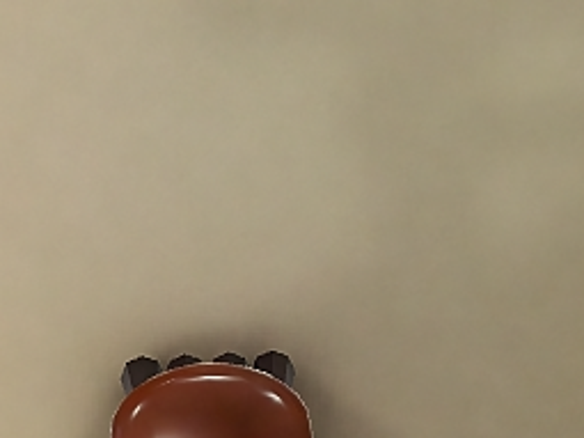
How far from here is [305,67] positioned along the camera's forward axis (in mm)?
223

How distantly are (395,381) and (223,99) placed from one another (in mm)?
61

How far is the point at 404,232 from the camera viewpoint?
223mm

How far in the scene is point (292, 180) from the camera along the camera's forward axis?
222 mm

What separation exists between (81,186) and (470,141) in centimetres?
7.3

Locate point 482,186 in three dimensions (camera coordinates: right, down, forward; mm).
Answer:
(35, -6, 224)

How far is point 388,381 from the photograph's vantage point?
0.221 metres

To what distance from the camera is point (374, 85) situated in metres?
0.224

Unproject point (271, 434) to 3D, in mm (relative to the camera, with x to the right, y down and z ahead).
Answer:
(-3, 35, 189)

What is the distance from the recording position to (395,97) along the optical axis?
0.224m

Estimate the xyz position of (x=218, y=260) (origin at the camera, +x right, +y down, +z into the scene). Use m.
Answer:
(-0.014, 0.008, 0.220)

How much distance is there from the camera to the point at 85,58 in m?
0.220

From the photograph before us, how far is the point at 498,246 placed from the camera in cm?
22.4

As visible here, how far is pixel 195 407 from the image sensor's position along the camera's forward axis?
18.9cm

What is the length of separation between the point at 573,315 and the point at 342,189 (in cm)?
4.9
